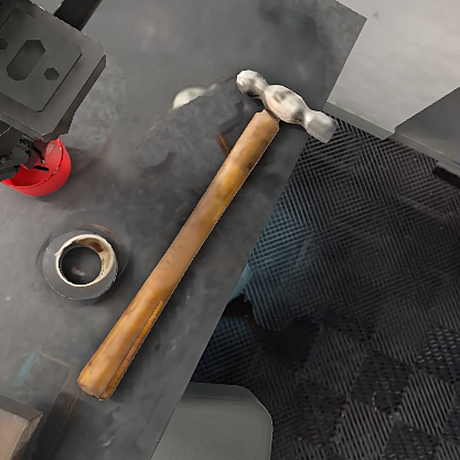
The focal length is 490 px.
How much jaw opening does the grey tape roll require? approx. 60 mm
the depth at the grey tape roll? approx. 416 mm
